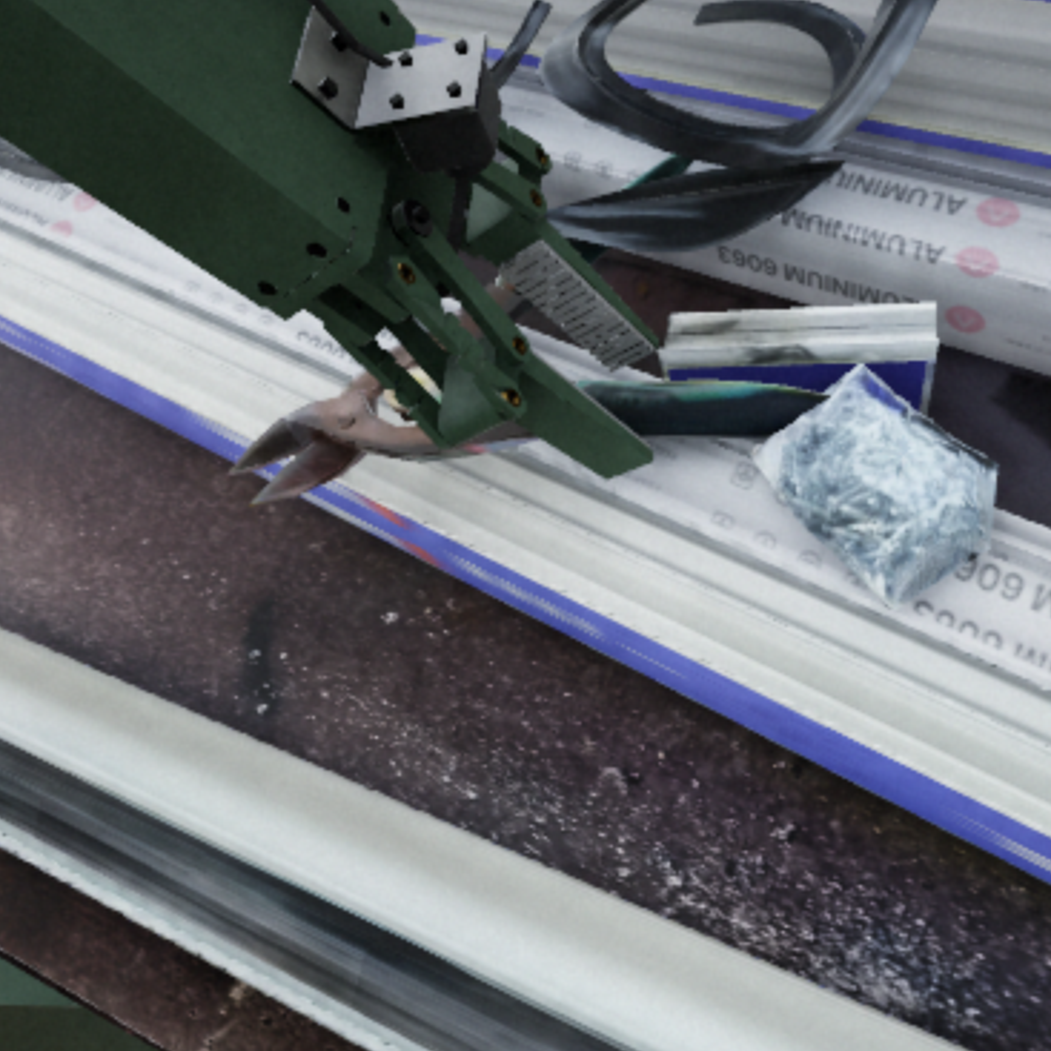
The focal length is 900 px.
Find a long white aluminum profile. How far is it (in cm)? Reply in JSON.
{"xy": [138, 748], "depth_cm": 40.9}
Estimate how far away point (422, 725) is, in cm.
40.4
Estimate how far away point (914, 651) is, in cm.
32.2
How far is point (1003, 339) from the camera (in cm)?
40.3
